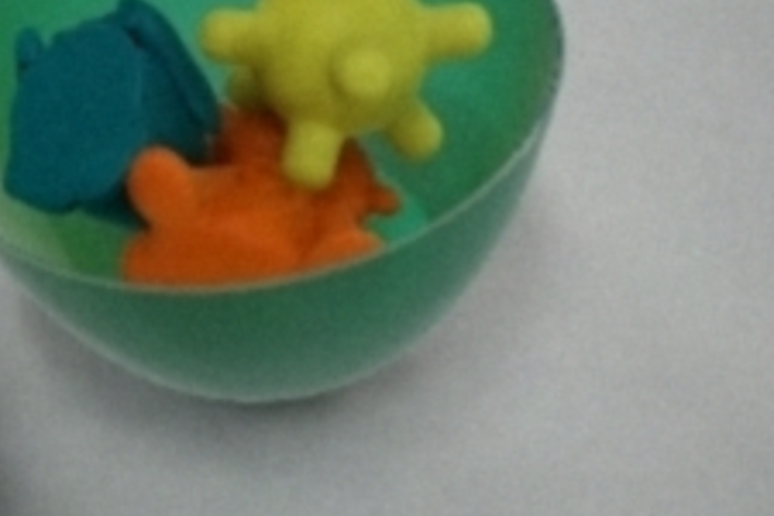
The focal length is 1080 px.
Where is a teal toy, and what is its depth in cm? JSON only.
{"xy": [87, 80], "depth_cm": 27.4}
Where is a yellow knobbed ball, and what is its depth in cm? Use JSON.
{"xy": [321, 49], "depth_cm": 26.2}
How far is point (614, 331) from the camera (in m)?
0.28
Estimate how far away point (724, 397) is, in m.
0.26
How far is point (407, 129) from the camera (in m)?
0.29
